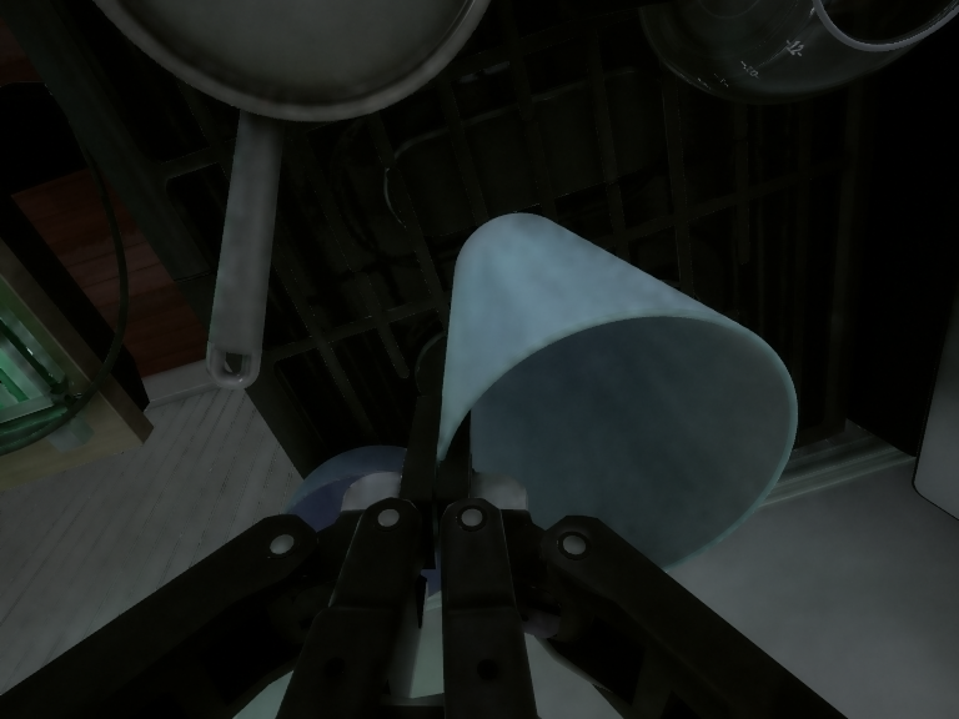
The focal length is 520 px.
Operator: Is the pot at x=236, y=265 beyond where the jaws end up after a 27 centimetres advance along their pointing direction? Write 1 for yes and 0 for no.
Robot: 0
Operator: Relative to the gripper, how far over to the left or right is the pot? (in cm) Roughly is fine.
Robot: Left by 12 centimetres.
